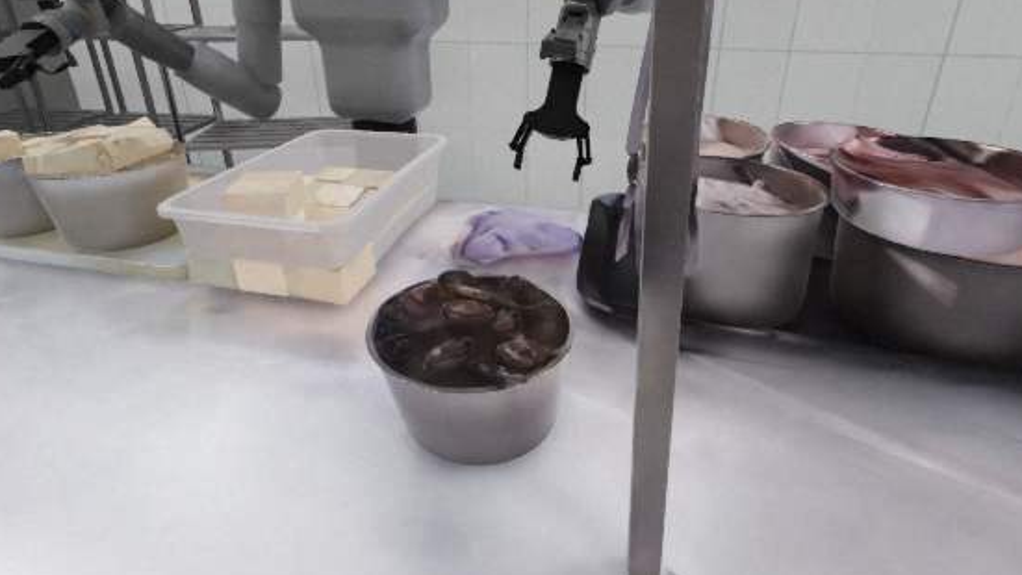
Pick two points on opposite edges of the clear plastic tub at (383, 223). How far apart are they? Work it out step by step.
Actual size ≈ 36.5 cm
Edges: (176, 227), (437, 181)
Size in pixels = √((437 - 176)² + (227 - 181)²) = 265 px
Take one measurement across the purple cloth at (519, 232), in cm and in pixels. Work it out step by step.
Actual size ≈ 16.8 cm
Edges: (448, 244), (560, 226)
Size in pixels = √((560 - 448)² + (244 - 226)²) = 113 px
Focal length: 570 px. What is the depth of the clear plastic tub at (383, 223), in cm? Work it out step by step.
Distance = focal length · actual size / size in pixels = 570 · 36.5 / 265 = 78.5 cm
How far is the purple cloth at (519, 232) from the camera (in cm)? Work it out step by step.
Distance = focal length · actual size / size in pixels = 570 · 16.8 / 113 = 84.7 cm
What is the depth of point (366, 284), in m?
0.71
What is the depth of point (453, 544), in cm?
39.6
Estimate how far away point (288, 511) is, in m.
0.42
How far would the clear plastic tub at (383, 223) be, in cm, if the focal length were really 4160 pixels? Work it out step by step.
Distance = focal length · actual size / size in pixels = 4160 · 36.5 / 265 = 573.0 cm
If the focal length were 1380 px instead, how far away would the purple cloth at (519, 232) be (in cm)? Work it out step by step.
Distance = focal length · actual size / size in pixels = 1380 · 16.8 / 113 = 205.2 cm
